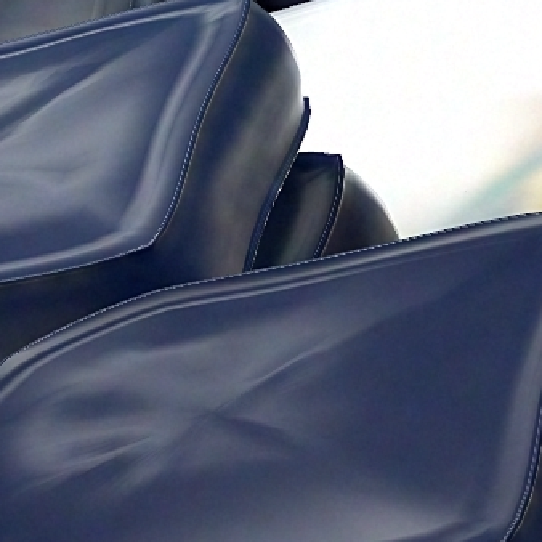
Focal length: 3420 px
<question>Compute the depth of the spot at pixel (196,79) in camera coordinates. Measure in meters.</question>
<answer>2.45</answer>
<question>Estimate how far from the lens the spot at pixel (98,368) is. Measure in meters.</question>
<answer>2.22</answer>
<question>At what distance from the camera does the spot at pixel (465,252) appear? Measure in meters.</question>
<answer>2.15</answer>
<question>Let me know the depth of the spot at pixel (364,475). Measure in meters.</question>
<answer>2.01</answer>
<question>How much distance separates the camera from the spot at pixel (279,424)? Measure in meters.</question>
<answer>2.08</answer>
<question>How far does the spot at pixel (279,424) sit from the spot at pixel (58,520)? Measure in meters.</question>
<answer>0.15</answer>
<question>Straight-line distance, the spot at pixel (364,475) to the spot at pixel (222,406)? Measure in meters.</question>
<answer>0.14</answer>
